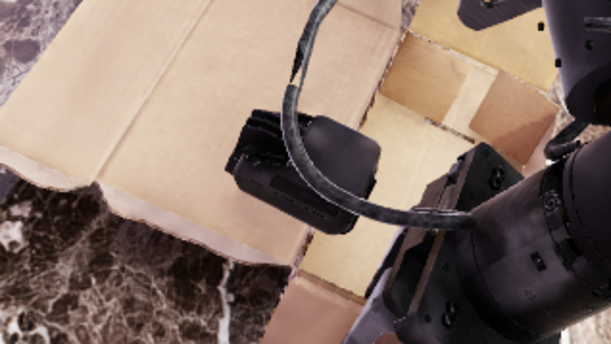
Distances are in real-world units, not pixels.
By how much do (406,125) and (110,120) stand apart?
18.2 cm

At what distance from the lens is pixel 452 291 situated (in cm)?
49.1

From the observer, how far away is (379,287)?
51.4cm

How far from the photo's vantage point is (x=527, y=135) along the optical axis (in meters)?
0.698

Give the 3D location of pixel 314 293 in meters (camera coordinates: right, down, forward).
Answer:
(0.004, 0.050, 0.555)

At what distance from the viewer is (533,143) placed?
0.699m

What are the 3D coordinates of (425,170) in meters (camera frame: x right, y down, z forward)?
(0.062, -0.001, 0.689)

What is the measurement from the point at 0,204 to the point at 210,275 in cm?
9.8

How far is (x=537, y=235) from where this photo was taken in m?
0.468

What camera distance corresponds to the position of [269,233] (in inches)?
22.38

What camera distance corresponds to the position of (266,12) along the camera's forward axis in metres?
0.660

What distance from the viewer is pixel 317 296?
55.5 cm

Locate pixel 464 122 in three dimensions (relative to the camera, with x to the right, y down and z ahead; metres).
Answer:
(0.086, -0.027, 0.720)

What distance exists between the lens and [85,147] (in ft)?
1.884

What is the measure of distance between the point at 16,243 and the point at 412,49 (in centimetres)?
22.4
